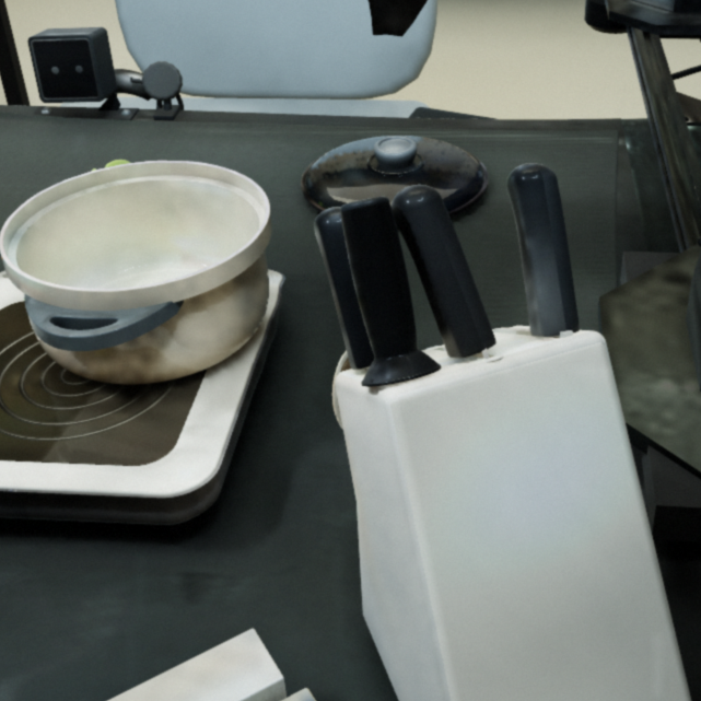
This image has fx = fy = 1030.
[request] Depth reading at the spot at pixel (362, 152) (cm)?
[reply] 67.5
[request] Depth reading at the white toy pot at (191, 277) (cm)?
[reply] 42.0
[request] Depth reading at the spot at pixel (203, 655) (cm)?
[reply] 33.9
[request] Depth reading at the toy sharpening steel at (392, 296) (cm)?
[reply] 29.0
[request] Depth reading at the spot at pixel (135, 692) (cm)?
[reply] 33.0
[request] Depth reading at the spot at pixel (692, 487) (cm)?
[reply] 39.0
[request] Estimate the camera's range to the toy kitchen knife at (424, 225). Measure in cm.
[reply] 29.3
